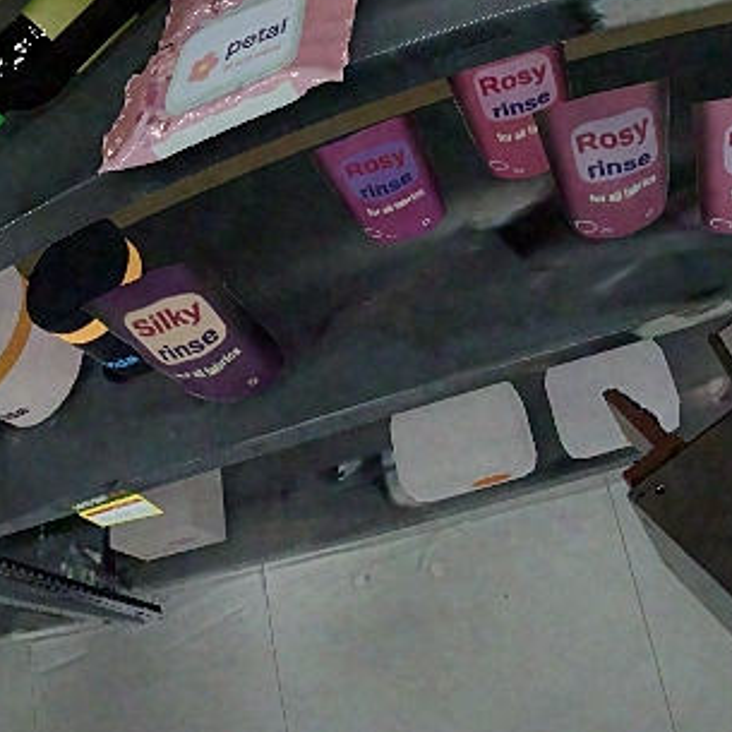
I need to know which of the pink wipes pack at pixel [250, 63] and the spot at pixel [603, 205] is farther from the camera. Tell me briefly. The spot at pixel [603, 205] is further.
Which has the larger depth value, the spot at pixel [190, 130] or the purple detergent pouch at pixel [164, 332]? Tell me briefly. The purple detergent pouch at pixel [164, 332] is more distant.
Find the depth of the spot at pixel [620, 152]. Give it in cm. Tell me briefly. It's 59.6 centimeters away.
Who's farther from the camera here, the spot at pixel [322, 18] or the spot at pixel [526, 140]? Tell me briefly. It's the spot at pixel [526, 140].
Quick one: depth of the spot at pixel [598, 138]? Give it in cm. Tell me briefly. It's roughly 59.1 centimeters from the lens.
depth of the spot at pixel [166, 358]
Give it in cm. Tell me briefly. 70.2 centimeters or so.
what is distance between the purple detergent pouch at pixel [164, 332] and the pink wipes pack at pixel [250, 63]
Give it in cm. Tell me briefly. Roughly 36.1 centimeters in a straight line.
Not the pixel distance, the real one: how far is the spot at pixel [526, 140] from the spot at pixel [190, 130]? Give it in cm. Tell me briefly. Straight line: 44.4 centimeters.
